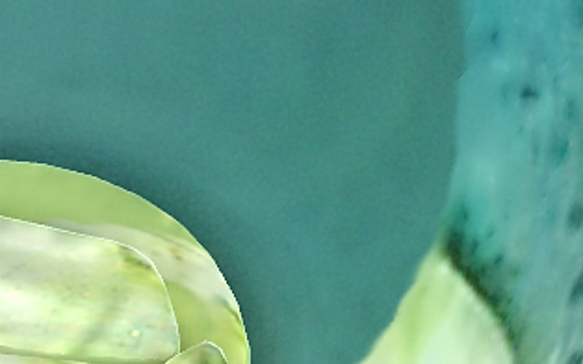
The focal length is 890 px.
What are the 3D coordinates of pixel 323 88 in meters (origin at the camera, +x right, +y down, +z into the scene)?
(0.009, -0.025, 0.242)

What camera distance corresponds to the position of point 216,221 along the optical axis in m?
0.246

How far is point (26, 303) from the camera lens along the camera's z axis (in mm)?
192

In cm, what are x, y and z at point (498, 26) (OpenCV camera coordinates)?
(4.5, -3.3, 19.9)

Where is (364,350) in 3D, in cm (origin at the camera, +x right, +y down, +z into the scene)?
(1.7, 3.9, 20.7)

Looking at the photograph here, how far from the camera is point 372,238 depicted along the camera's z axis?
22.2 centimetres

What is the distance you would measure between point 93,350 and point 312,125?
0.295 feet

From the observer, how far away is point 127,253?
207mm

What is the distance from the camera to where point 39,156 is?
26.0cm

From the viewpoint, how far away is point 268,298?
0.751 ft

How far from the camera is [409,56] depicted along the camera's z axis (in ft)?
0.732

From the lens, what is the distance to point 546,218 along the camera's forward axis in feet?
0.570

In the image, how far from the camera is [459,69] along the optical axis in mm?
210
